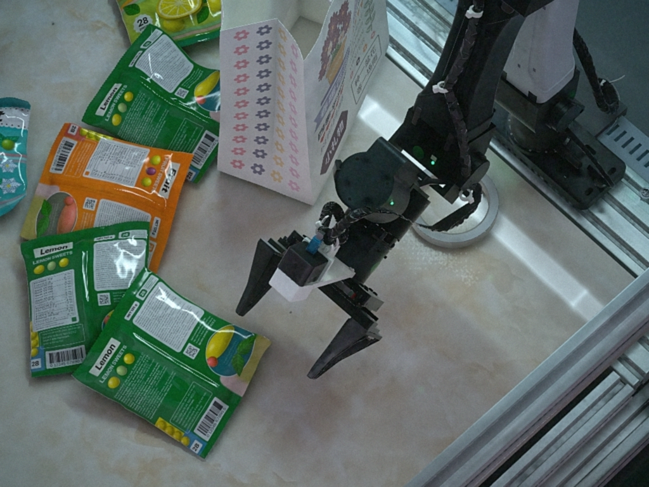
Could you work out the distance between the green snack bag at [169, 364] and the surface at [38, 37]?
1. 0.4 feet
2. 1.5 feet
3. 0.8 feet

2

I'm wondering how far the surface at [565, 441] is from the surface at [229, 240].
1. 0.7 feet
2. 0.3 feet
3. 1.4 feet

3

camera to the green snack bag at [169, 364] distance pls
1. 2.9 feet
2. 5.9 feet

2

